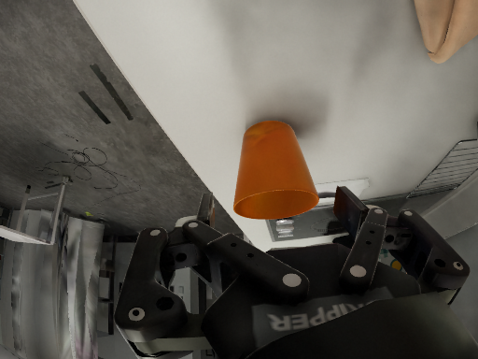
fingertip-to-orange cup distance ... 0.013 metres
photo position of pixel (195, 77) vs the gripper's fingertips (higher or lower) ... higher
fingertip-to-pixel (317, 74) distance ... 0.104 metres
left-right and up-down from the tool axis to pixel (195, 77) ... 0.058 metres left; 0.084 metres up
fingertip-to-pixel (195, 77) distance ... 0.110 metres
